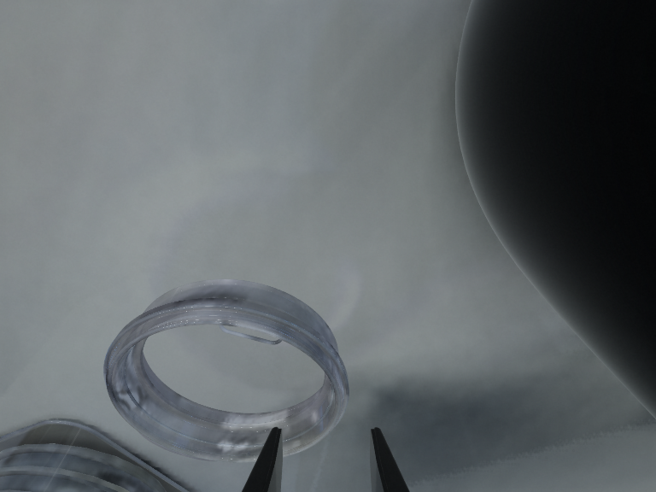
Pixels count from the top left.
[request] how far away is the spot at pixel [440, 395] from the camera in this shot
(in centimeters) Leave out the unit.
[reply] 14.9
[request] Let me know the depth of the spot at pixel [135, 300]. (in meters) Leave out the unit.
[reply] 0.121
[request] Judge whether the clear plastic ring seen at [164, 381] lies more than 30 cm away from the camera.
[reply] No.
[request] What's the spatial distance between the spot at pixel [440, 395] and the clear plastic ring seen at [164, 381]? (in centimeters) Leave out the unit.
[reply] 10.7
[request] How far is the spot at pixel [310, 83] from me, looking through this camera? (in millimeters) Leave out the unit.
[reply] 85
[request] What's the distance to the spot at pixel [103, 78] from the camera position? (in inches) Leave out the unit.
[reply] 3.3
